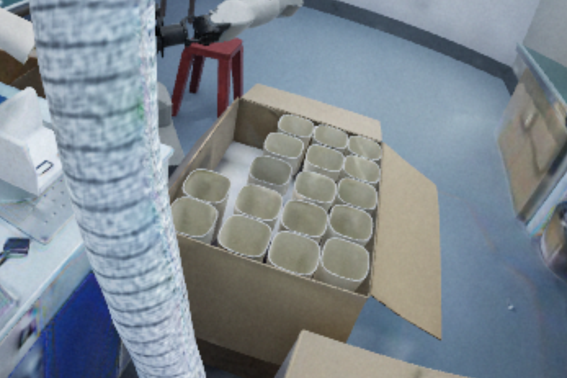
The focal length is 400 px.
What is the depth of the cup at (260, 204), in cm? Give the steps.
Physical span ≈ 11.4 cm
Edges: (237, 193), (279, 214)
Apparent span = √((279 - 237)² + (214 - 193)²) = 47 px
Depth = focal length · physical span / apparent span = 400 · 11.4 / 47 = 97.0 cm
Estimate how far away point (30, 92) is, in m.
0.727
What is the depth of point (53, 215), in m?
0.652
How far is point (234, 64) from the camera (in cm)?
231.4
